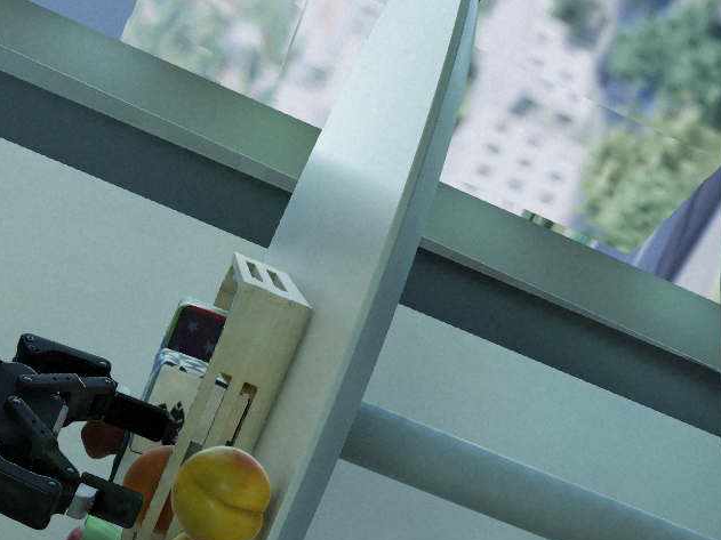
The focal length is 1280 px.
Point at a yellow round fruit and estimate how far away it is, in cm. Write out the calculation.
Position in the image: (221, 498)
Endpoints: (172, 482), (263, 511)
Apparent span = sqrt((263 - 172)^2 + (511 - 482)^2) = 96 px
Real span ≈ 5.7 cm
Depth = focal length * real span / apparent span = 1280 * 5.7 / 96 = 76.0 cm
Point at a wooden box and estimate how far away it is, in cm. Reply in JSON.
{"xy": [242, 352], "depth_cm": 94.2}
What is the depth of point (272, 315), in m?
0.940
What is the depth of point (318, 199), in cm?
123.6
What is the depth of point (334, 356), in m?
0.761
